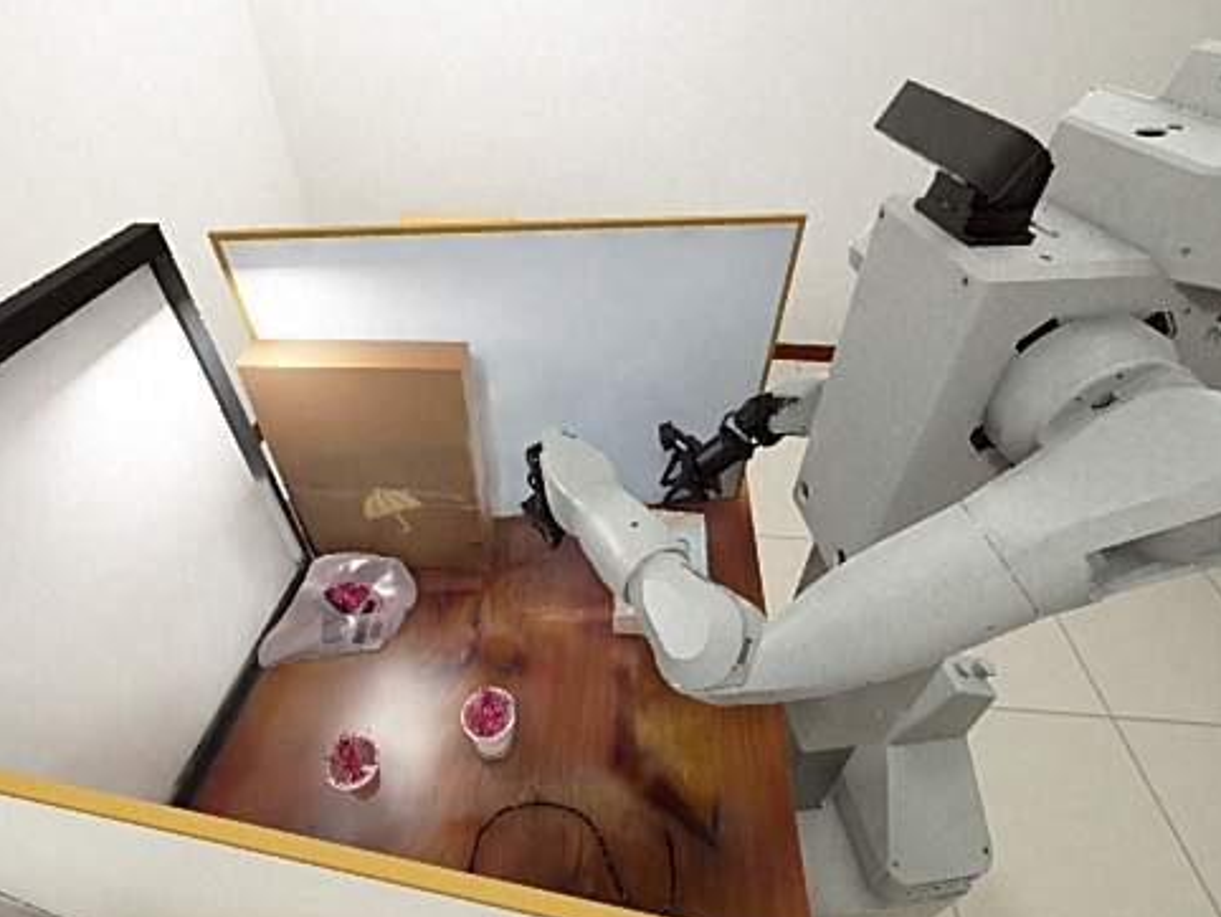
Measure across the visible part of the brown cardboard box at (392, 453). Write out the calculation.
Real span ≈ 33.0 cm
Edges: (268, 453), (480, 453)
Span in pixels = 480 - 268 = 212 px
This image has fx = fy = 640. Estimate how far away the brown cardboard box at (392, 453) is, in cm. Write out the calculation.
Distance = focal length * real span / span in pixels = 640 * 33.0 / 212 = 99.6 cm
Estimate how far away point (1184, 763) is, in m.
1.694
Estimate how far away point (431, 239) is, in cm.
88.8
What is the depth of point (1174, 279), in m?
0.530
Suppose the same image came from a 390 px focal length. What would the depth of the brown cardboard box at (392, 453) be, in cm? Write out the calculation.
Distance = focal length * real span / span in pixels = 390 * 33.0 / 212 = 60.7 cm
